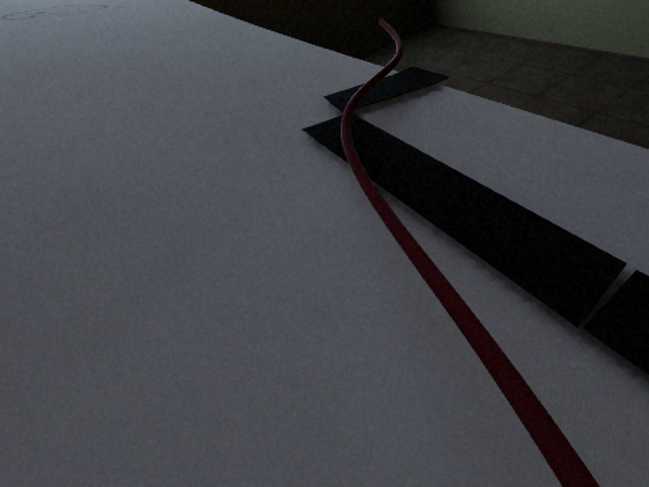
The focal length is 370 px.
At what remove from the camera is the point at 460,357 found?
0.05 m

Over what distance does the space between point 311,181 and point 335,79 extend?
0.255 feet

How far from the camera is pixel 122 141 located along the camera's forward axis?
112 millimetres

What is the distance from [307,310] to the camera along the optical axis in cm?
5.7

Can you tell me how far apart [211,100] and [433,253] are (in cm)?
10.6

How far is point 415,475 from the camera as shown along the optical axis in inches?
1.50

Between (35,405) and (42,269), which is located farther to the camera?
(42,269)

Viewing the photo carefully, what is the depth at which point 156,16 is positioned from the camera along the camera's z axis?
0.27 m

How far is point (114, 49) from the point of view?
20.5cm

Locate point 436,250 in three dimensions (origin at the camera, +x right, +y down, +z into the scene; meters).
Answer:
(0.020, 0.001, 0.065)

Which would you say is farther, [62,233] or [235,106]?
[235,106]

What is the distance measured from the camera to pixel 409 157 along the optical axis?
0.291 feet

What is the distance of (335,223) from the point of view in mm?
73

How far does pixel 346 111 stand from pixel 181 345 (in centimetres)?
7.4

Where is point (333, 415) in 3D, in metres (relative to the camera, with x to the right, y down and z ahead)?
(0.001, 0.021, 0.044)

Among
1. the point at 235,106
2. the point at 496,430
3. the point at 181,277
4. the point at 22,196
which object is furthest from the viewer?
the point at 235,106

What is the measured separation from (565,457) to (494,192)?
5.6 centimetres

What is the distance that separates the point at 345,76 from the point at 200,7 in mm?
208

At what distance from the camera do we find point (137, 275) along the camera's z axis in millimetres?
66

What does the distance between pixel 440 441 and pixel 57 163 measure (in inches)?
4.47

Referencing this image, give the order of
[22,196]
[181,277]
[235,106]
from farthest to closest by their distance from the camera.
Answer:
[235,106] > [22,196] > [181,277]

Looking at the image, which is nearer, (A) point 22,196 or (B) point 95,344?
(B) point 95,344

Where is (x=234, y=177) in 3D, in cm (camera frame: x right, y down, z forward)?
(-2.1, -1.6, 9.0)
